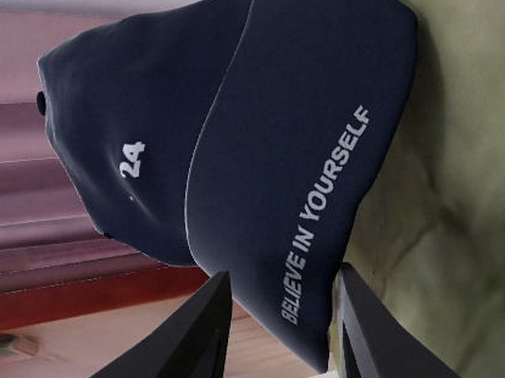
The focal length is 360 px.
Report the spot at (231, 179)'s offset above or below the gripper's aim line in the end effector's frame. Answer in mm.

17 mm up

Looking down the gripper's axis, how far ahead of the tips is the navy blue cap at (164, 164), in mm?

approximately 59 mm

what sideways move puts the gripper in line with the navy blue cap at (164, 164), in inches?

2.1 in left

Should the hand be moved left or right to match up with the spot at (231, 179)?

left

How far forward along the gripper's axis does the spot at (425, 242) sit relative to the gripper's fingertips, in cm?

approximately 2.5 cm

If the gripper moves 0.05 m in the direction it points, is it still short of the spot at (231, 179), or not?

no

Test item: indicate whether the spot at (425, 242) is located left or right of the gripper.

right

